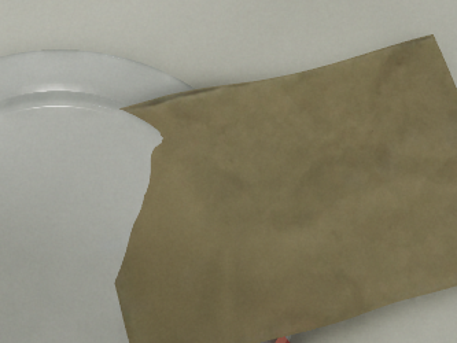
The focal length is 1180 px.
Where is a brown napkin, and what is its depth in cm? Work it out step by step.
Position in the image: (312, 243)
Edge pixels: (268, 78), (335, 323)
Size in pixels = √((335 − 268)² + (323 − 78)²) = 254 px
Real size ≈ 10.6 cm
Distance = focal length × real size / size in pixels = 1180 × 10.6 / 254 = 49.2 cm
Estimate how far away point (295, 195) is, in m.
0.471
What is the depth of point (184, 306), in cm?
44.0
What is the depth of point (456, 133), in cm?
49.4
